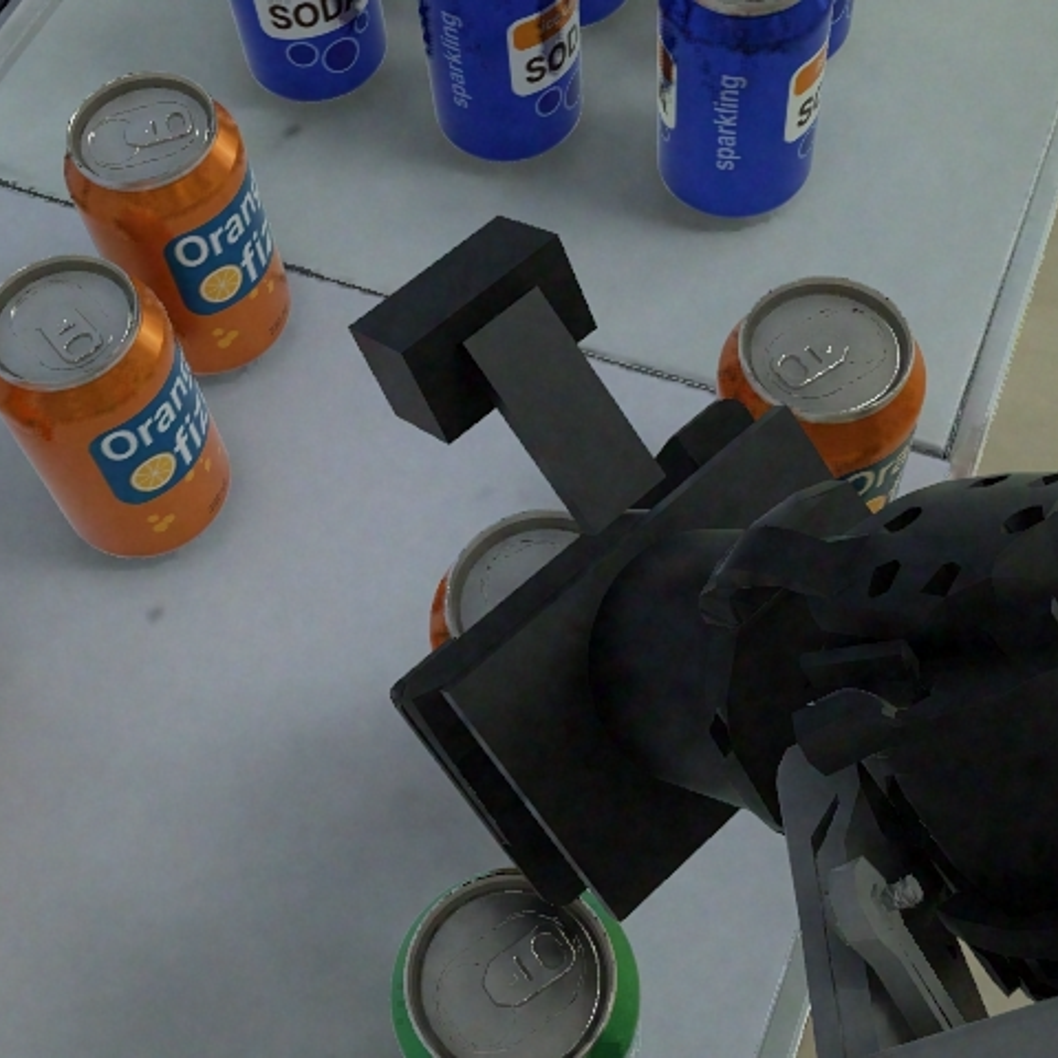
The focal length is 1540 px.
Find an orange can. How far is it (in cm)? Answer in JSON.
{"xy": [109, 435], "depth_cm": 51.3}
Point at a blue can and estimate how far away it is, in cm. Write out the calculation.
Pixel: (728, 111)
Opposite edges: (656, 109), (819, 109)
Apparent size = 819 - 656 = 163 px
Actual size ≈ 6.4 cm
Distance = focal length × actual size / apparent size = 1540 × 6.4 / 163 = 60.5 cm
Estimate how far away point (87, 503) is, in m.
0.548
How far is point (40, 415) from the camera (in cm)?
50.2
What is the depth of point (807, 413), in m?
0.465
